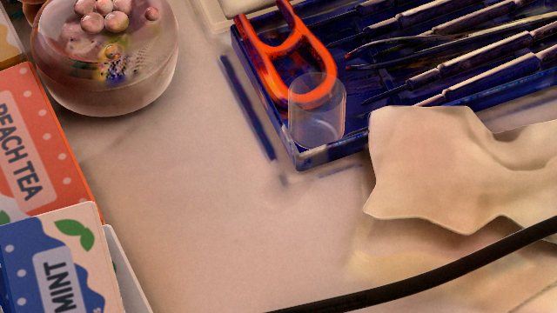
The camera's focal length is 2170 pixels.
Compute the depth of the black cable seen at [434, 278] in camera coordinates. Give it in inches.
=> 27.5
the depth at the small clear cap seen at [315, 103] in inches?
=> 30.1
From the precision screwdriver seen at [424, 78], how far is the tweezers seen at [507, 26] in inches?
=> 1.6
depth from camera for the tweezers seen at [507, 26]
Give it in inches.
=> 30.9
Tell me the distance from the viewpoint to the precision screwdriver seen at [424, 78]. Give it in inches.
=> 30.4
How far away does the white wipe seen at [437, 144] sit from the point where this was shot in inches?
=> 29.5
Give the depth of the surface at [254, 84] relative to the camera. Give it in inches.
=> 30.6
